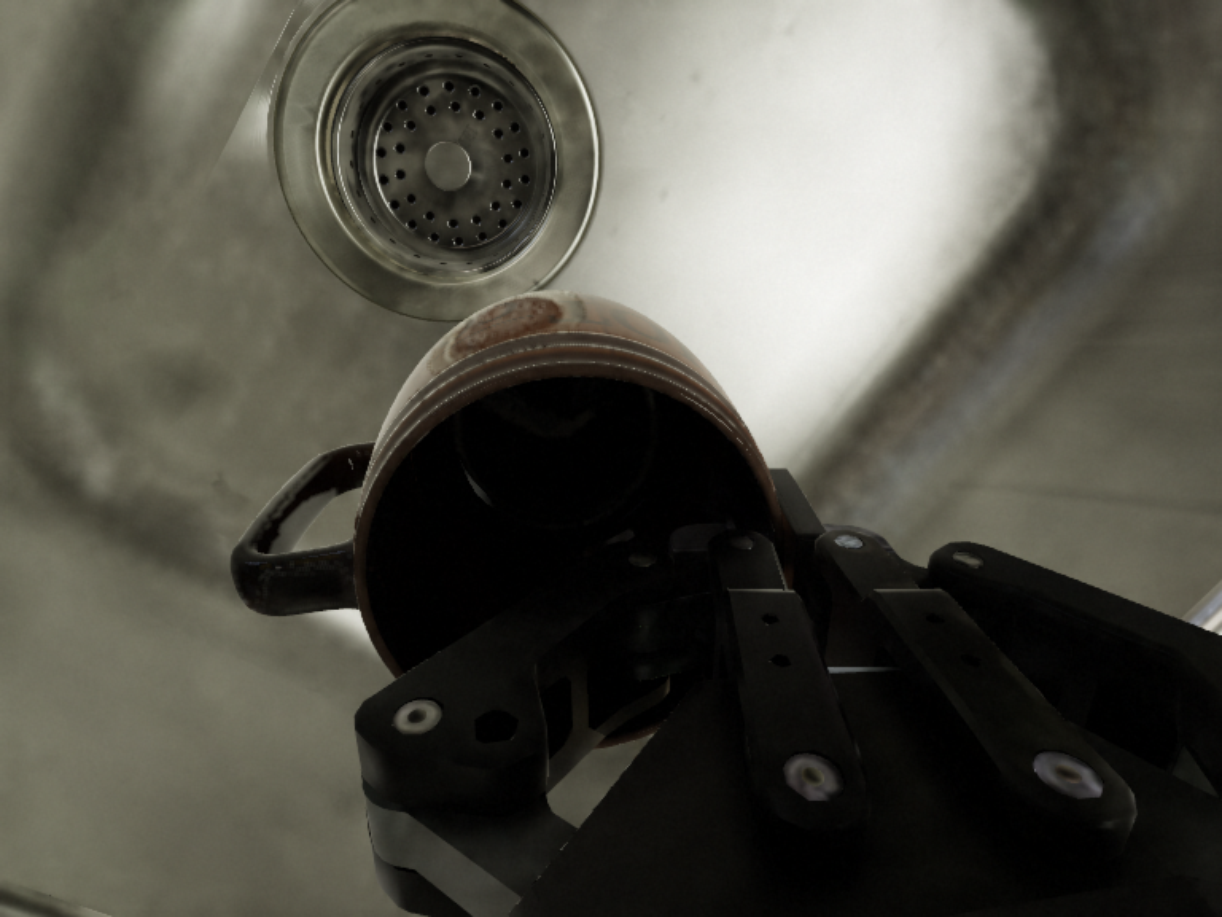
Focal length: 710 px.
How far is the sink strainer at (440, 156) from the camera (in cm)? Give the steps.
Physical size ≈ 8.3 cm
Edge pixels: (332, 156), (558, 156)
Size in pixels = 558 − 332 = 226 px
Depth = focal length × physical size / size in pixels = 710 × 8.3 / 226 = 26.1 cm
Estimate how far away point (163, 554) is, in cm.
28.2
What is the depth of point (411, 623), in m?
0.16
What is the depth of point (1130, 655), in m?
0.10
